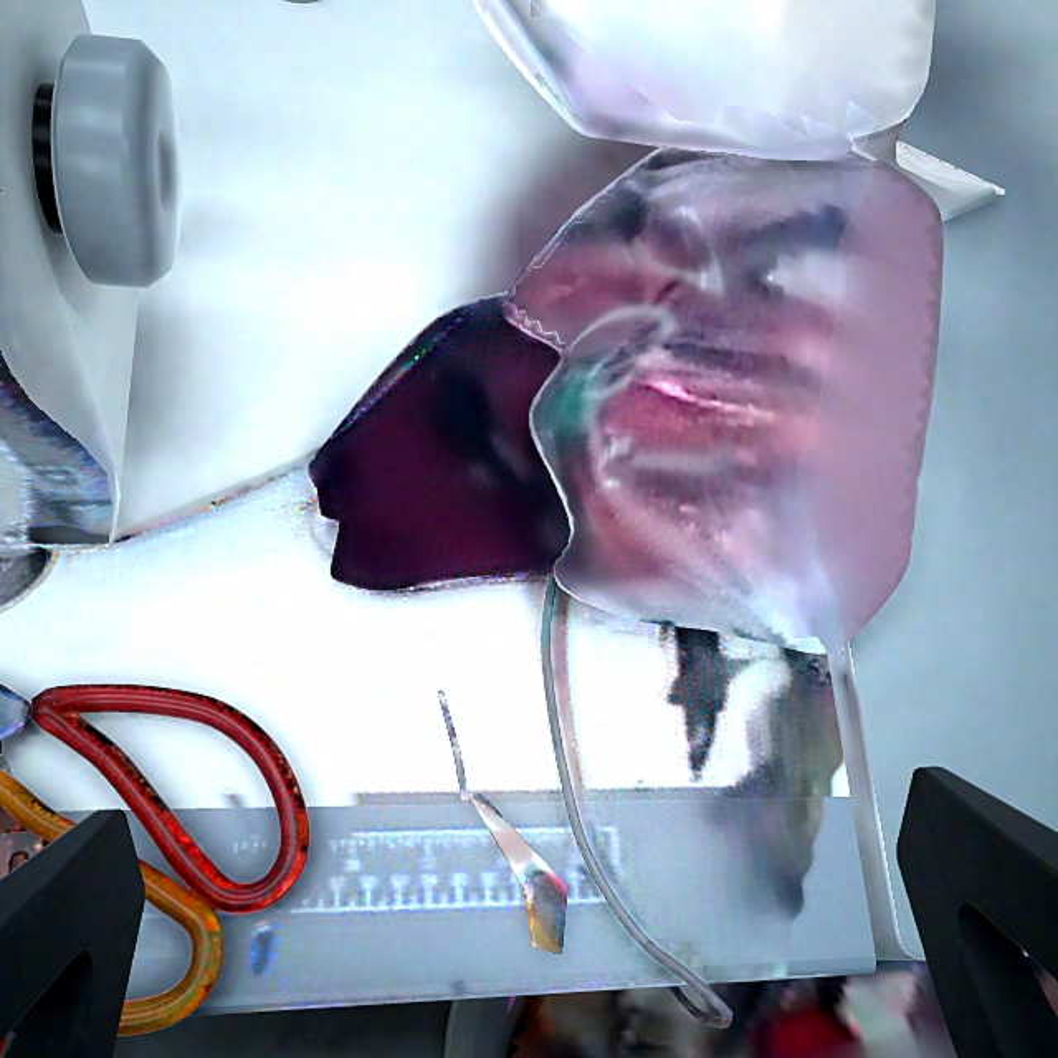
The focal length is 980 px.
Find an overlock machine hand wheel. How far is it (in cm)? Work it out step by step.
Pixel: (114, 138)
Endpoints: (106, 36), (106, 285)
Size in the image = 285 - 36 = 249 px
Physical size ≈ 6.3 cm
Depth = focal length × physical size / size in the image = 980 × 6.3 / 249 = 24.8 cm
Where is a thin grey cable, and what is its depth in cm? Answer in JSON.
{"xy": [567, 787], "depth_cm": 34.5}
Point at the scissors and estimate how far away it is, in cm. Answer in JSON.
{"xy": [57, 723], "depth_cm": 31.6}
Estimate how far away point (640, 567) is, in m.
0.339
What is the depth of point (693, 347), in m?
0.337
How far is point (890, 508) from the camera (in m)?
0.363
